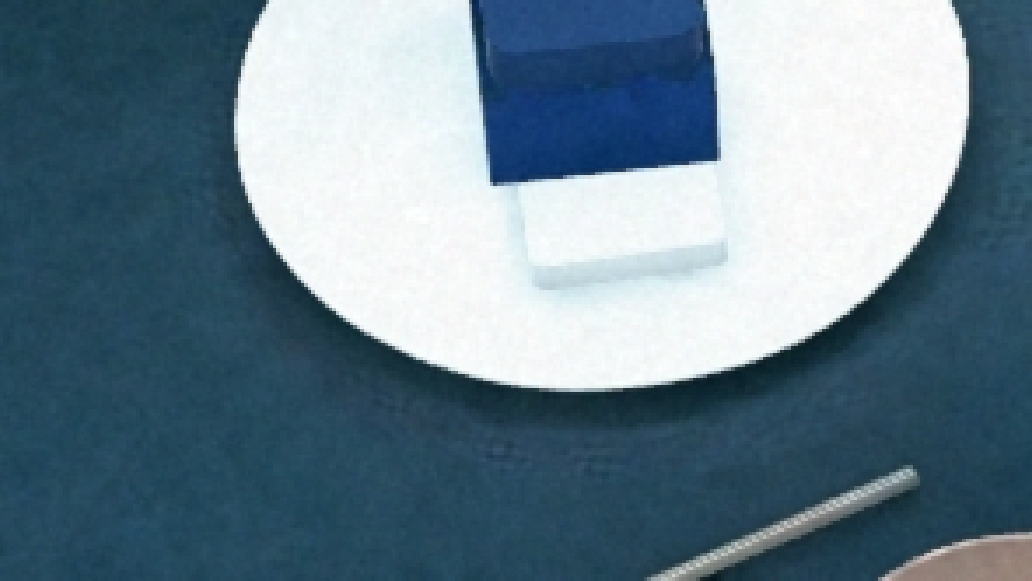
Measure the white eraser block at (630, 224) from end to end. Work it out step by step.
Real size: about 5.6 cm
Endpoints: (525, 237), (723, 214)
Size in pixels = sqrt((723 - 525)^2 + (237 - 214)^2) = 199 px
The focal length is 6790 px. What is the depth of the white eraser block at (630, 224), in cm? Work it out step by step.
Depth = focal length * real size / size in pixels = 6790 * 5.6 / 199 = 191.1 cm
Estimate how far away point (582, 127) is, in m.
1.91
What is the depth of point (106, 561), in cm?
186.3
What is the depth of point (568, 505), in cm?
186.0
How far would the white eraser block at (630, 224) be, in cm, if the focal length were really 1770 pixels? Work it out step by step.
Depth = focal length * real size / size in pixels = 1770 * 5.6 / 199 = 49.8 cm
